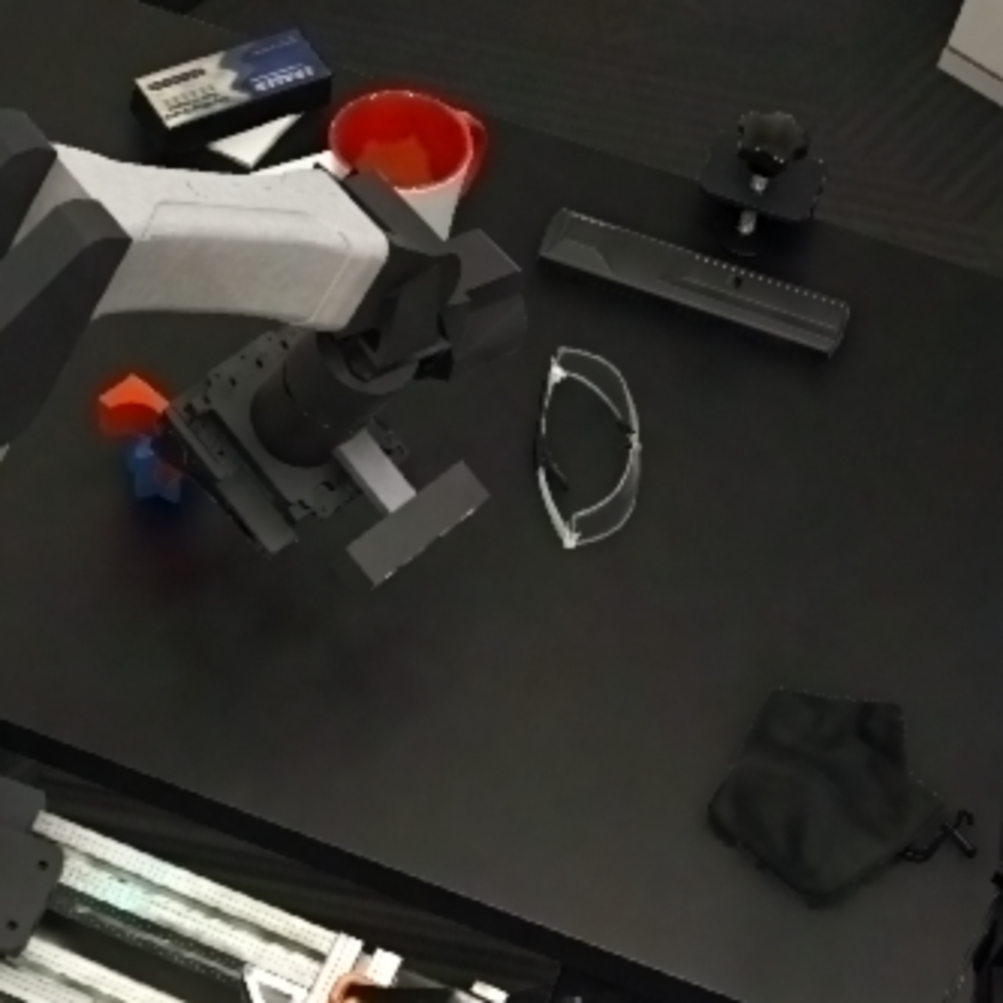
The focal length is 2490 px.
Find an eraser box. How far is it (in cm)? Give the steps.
Location: (305, 85)
Edges: (139, 122), (325, 61)
Span in pixels = sqrt((325 - 139)^2 + (122 - 61)^2) = 196 px
Physical span: about 13.5 cm
Distance from the camera = focal length * physical span / span in pixels = 2490 * 13.5 / 196 = 171.5 cm
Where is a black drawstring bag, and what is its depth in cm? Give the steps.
Location: (802, 787)
Edges: (756, 710), (903, 858)
Span in pixels = sqrt((903 - 756)^2 + (858 - 710)^2) = 209 px
Physical span: about 11.8 cm
Distance from the camera = focal length * physical span / span in pixels = 2490 * 11.8 / 209 = 140.6 cm
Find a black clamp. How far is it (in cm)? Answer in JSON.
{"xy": [757, 161], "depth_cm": 160.2}
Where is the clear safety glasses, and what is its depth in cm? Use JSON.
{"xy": [609, 381], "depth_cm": 157.5}
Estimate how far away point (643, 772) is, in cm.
142.9
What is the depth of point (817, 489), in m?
1.555
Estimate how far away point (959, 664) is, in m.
1.483
